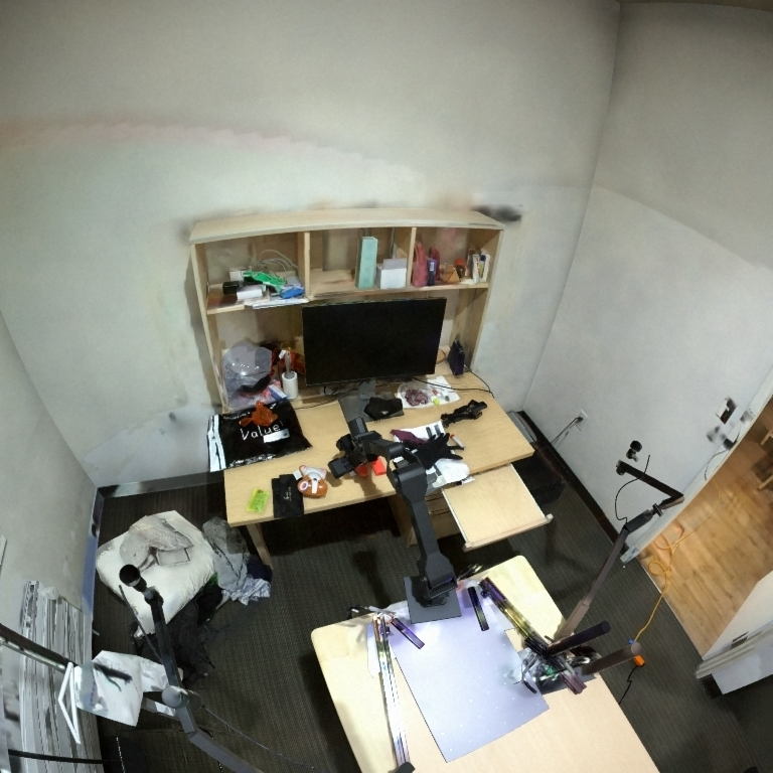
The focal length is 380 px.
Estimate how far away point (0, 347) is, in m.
1.038
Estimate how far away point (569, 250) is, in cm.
191.3
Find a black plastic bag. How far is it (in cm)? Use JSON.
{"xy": [226, 446], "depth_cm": 136.5}
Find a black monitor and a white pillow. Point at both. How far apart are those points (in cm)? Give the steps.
Black monitor: pixel (397, 326), depth: about 139.0 cm
White pillow: pixel (175, 596), depth: about 123.9 cm
Difference across the image: about 142.4 cm
Depth difference = 139.0 - 123.9 = 15.1 cm
Distance = sqrt(difference across the image^2 + depth difference^2) = sqrt(142.4^2 + 15.1^2) = 143.2 cm
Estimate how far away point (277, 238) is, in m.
1.370
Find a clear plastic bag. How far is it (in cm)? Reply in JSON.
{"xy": [235, 369], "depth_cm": 149.7}
